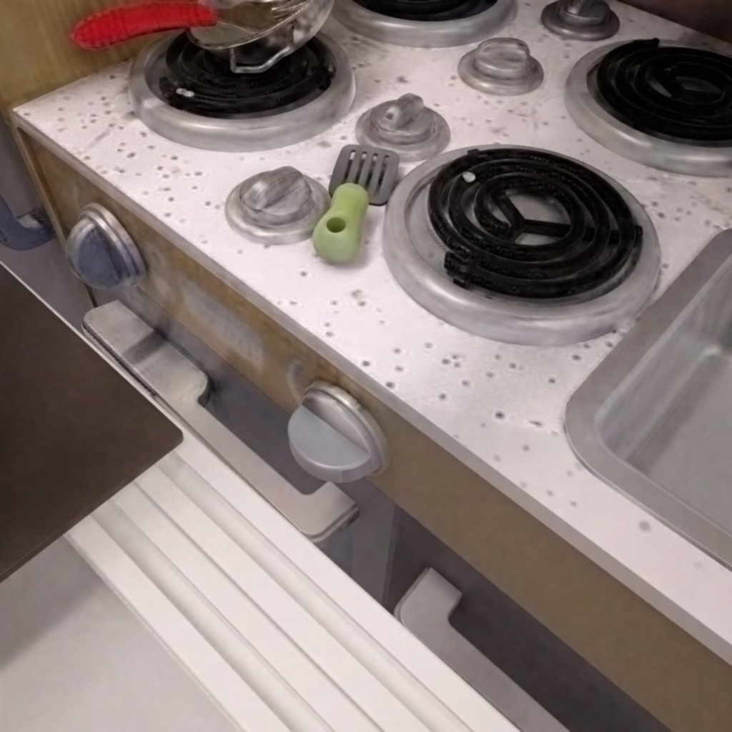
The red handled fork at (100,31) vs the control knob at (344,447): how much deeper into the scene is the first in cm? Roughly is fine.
5

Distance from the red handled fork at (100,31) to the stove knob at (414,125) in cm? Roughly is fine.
18

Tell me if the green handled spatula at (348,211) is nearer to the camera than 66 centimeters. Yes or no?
yes

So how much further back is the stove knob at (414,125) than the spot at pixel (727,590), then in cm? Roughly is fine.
15

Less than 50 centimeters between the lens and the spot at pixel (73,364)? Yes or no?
yes

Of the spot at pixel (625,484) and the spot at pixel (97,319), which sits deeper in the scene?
spot at pixel (97,319)

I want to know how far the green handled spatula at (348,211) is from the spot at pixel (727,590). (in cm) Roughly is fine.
22

